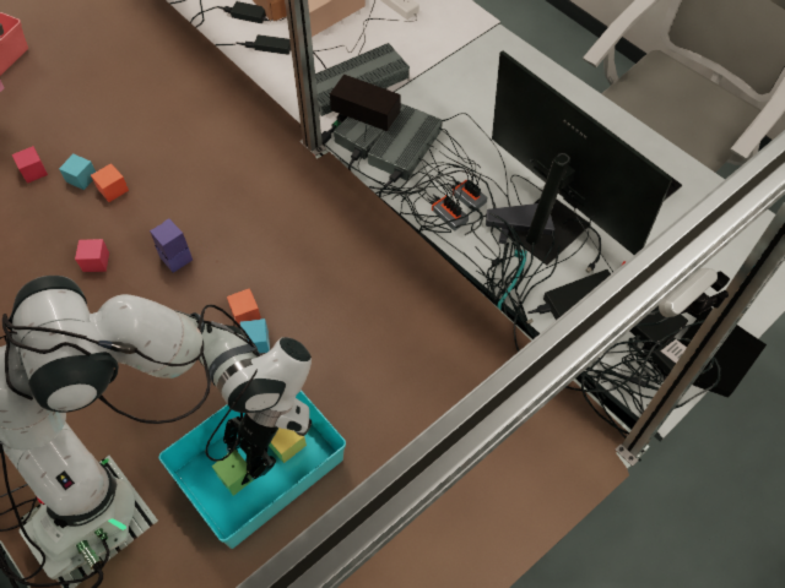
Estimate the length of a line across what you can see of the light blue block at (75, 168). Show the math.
Physical size ≈ 8.3 cm
Opposite edges: (67, 160), (90, 183)
Apparent size = √((90 - 67)² + (183 - 160)²) = 33 px
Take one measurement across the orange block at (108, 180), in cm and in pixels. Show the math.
Physical size ≈ 8.3 cm
Opposite edges: (102, 169), (118, 196)
Apparent size = √((118 - 102)² + (196 - 169)²) = 31 px
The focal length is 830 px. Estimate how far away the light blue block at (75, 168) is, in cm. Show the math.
Depth = focal length × physical size / apparent size = 830 × 8.3 / 33 = 208.8 cm
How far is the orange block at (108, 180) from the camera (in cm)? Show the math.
Depth = focal length × physical size / apparent size = 830 × 8.3 / 31 = 222.2 cm
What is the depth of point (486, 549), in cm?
175.7
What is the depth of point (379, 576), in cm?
172.7
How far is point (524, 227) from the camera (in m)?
2.161
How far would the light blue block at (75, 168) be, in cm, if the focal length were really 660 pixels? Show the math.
Depth = focal length × physical size / apparent size = 660 × 8.3 / 33 = 166.0 cm
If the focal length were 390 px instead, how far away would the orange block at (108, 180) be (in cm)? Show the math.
Depth = focal length × physical size / apparent size = 390 × 8.3 / 31 = 104.4 cm
